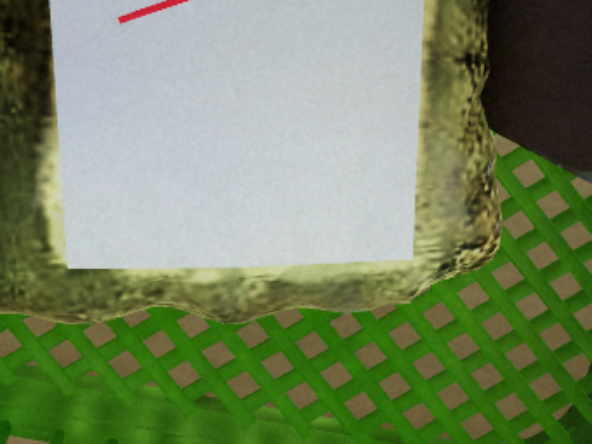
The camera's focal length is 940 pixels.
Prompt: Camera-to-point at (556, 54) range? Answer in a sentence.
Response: The depth of the point at (556, 54) is 12.3 centimetres.

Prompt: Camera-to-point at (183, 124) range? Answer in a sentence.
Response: The depth of the point at (183, 124) is 12.8 centimetres.

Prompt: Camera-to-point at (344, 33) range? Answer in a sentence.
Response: The depth of the point at (344, 33) is 12.8 centimetres.

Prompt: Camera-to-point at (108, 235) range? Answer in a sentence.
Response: The depth of the point at (108, 235) is 13.1 centimetres.

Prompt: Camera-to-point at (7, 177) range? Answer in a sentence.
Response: The depth of the point at (7, 177) is 12.9 centimetres.

